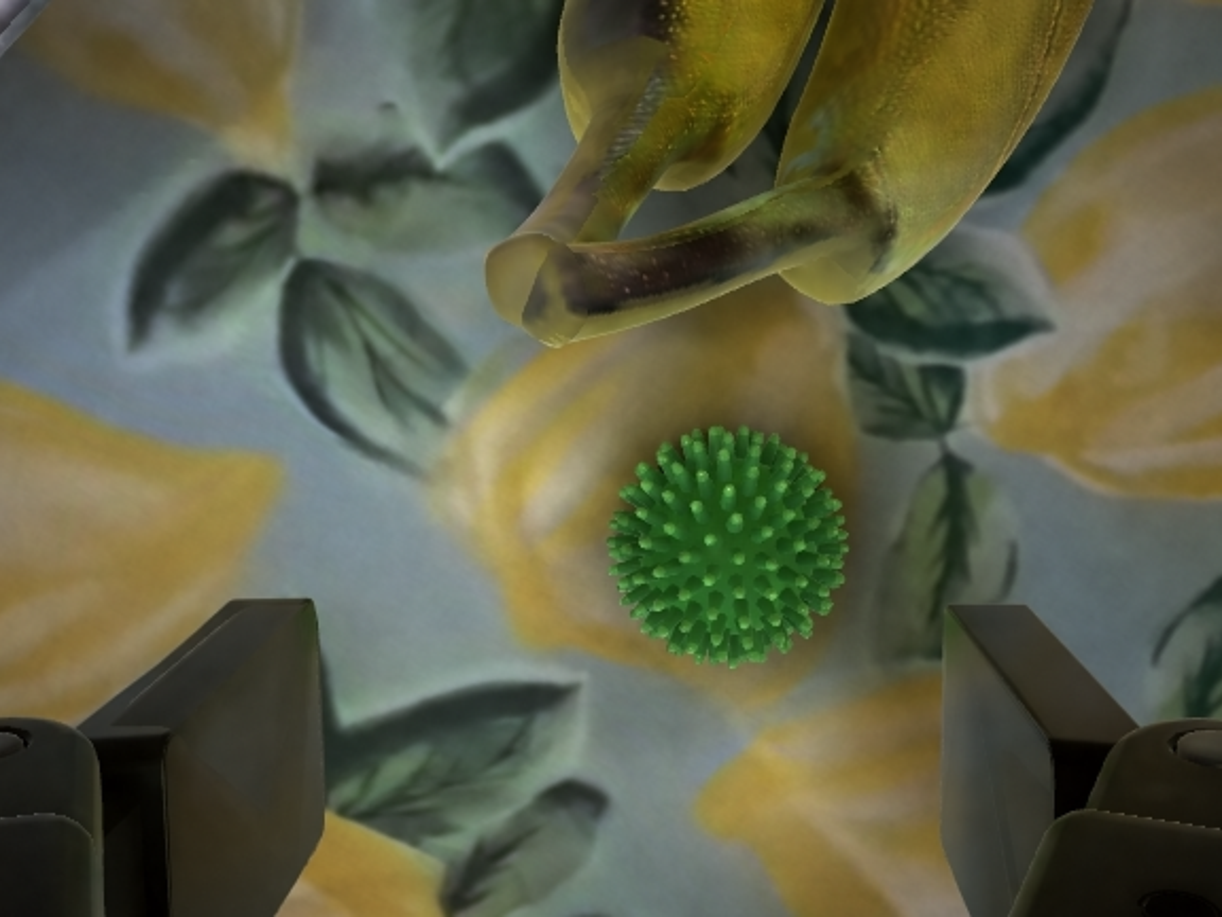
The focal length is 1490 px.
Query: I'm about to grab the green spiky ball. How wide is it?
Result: 1.4 inches
